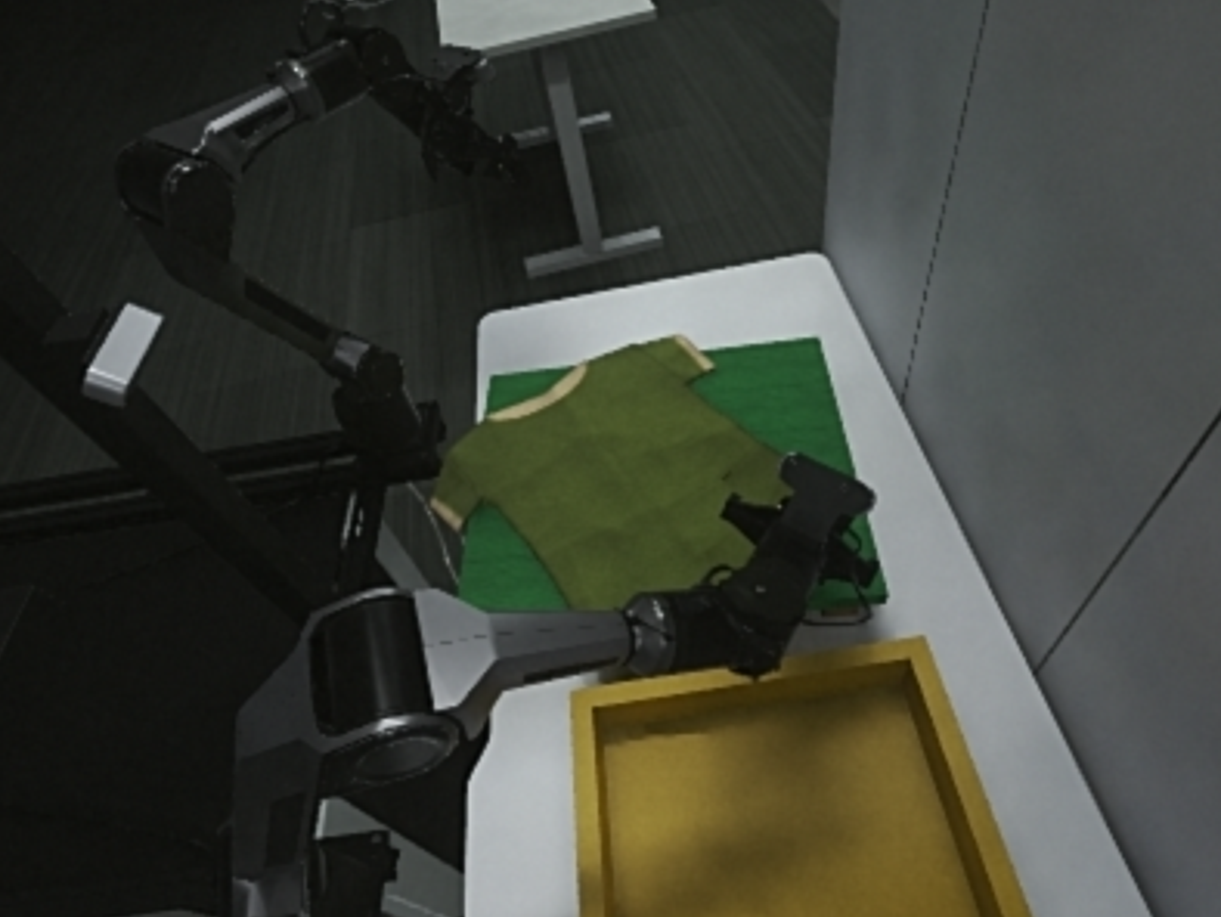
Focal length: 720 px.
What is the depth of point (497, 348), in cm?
117.7
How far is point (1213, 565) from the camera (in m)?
0.472
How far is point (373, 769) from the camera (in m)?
0.384
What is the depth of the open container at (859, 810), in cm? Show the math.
Physical size ~ 35.9 cm
Opposite edges: (576, 871), (991, 814)
Apparent size = sqrt((991 - 576)**2 + (871 - 814)**2) = 419 px
Depth = focal length * physical size / apparent size = 720 * 35.9 / 419 = 61.7 cm
